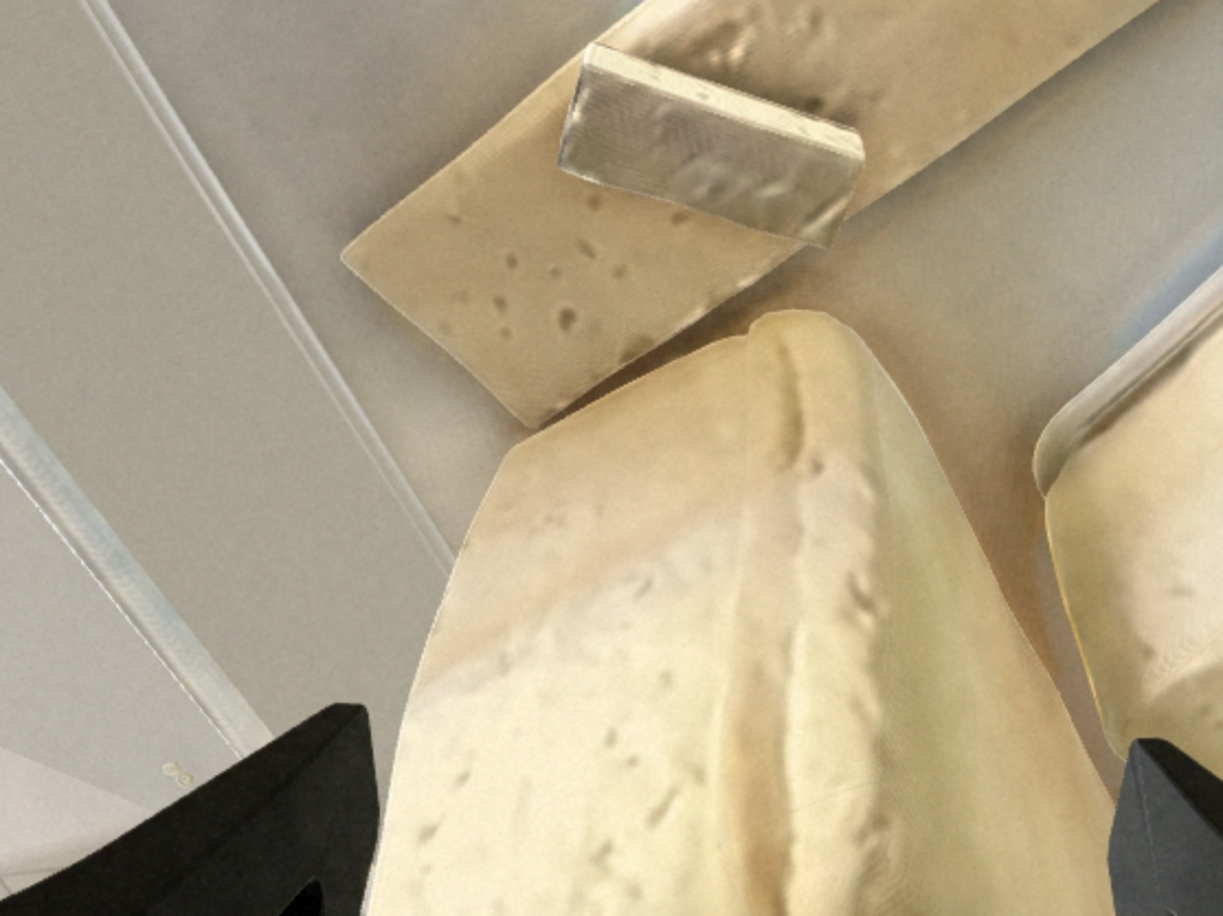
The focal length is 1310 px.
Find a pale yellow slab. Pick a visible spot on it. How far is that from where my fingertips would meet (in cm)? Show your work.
Where the fingertips would meet: pixel (748, 776), depth ~ 11.6 cm
Pale yellow slab: pixel (802, 176), depth ~ 21.8 cm
Forward = object depth - fingertip depth = 21.8 - 11.6 = 10.2 cm
Right of the fingertips ~ 0.7 cm
Down from the fingertips ~ -7.3 cm
Total distance = sqrt(forward**2 + right**2 + down**2) = sqrt(10.2**2 + 0.7**2 + (-7.3)**2) = 12.6 cm
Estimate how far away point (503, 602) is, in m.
0.209
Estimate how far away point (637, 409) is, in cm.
24.4
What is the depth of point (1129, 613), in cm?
21.5
